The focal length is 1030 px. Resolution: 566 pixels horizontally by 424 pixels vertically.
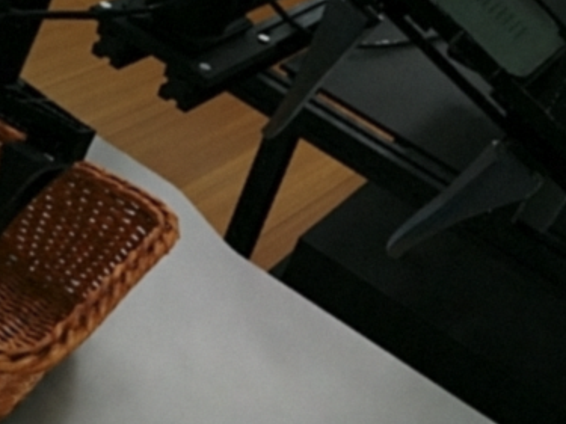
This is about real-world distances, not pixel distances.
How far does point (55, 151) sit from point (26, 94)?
3.8 centimetres

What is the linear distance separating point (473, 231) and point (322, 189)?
1.359 meters

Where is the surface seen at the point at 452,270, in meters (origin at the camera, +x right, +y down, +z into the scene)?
(0.201, 0.071, 1.234)

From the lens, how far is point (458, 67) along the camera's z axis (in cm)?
108.9

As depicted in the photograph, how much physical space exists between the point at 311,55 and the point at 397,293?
2.407 feet

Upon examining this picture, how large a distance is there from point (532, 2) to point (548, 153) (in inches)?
4.44

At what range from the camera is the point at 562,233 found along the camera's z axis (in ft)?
2.924

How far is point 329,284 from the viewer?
3.893 feet

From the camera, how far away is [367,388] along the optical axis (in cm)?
69.8

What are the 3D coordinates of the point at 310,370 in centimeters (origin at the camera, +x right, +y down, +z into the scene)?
(1.8, 10.7, 69.3)

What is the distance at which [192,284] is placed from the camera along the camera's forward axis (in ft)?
2.366

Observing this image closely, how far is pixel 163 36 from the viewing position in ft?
2.779

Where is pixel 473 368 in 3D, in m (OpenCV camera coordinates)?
(0.209, 0.173, 1.133)

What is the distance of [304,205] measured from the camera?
2178 millimetres

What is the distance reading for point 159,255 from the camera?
588mm

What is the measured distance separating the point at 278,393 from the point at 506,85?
0.301 meters

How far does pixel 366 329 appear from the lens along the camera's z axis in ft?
3.889
